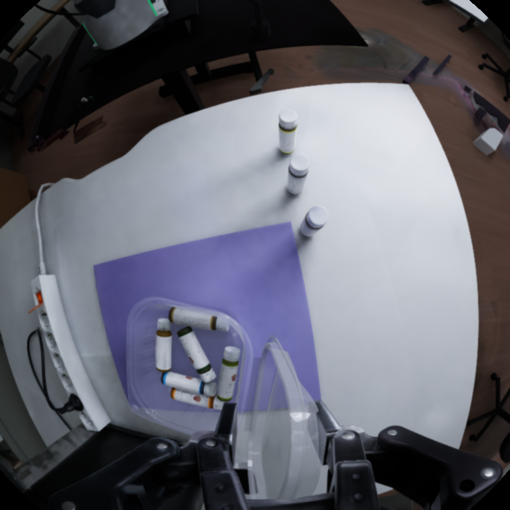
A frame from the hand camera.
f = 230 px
1. How far are the fingers' ends from the food colouring bottle at (226, 380)? Use a full sentence.
Measured at the fingertips, my distance to the food colouring bottle at (226, 380) is 0.17m.
2. To get my fingers lined up with the white bottle at (161, 366), which way and how far do I move sideways? Use a full sentence.
In the left-right direction, the white bottle at (161, 366) is displaced from the claw by 0.14m left.
3. Give me the fingertip distance to the white power strip at (62, 336). Use a full sentence.
The gap from the gripper tips to the white power strip at (62, 336) is around 0.42m.
